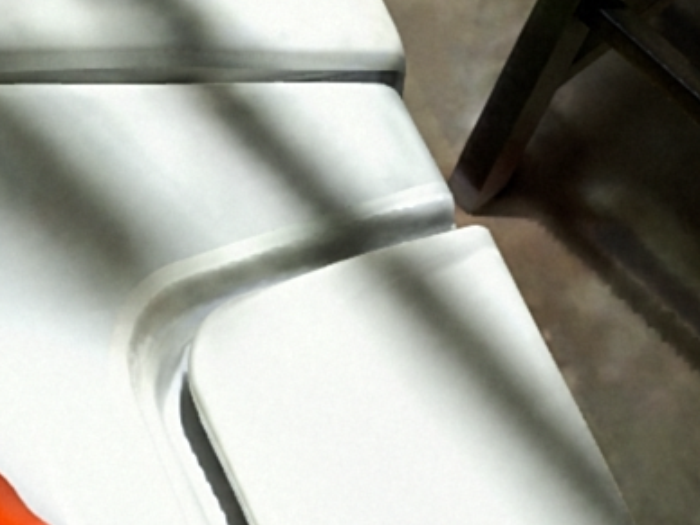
How far away does point 608,455 sit from the point where this was shot?
A: 322 millimeters
B: 1545 millimeters
C: 147 millimeters
D: 705 millimeters

B

How far away does the black stool at 540,60 sit from the point where this was shot?
A: 792 millimeters
B: 1463 millimeters
C: 2704 millimeters

B

How far away does point 253,522 sit from the point where this was shot?
A: 318 millimeters
B: 1810 millimeters
C: 1014 millimeters
D: 568 millimeters

D

How far away does point 309,246 sit from the point where this was shot?
A: 647 millimeters
B: 306 millimeters

A

